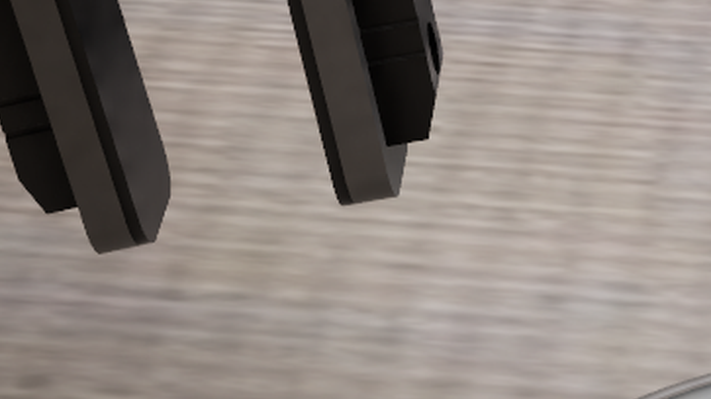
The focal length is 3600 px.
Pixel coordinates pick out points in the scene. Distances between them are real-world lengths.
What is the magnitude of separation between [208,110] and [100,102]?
0.187 meters

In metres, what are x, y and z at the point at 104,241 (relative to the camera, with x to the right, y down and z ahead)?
(-0.030, 0.005, 0.426)

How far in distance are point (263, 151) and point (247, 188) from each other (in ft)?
0.051

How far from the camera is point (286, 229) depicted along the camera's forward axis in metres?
0.562

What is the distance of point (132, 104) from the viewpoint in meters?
0.433

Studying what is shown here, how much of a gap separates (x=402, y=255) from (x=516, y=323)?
0.093 ft

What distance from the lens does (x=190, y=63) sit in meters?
0.625

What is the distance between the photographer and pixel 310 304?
538mm

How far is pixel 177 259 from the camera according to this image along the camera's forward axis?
1.808ft

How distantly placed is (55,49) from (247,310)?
0.411 feet

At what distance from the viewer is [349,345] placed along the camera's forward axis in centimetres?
52.6

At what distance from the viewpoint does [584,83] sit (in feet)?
2.041

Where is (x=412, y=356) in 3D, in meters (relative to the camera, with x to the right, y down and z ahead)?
(0.008, 0.023, 0.523)

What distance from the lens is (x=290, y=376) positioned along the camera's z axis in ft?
1.692

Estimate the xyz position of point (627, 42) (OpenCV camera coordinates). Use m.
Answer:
(0.048, -0.028, 0.641)

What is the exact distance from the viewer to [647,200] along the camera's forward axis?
577 mm

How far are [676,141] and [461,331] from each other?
8.4 centimetres

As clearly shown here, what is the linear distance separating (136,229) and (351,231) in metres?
0.140
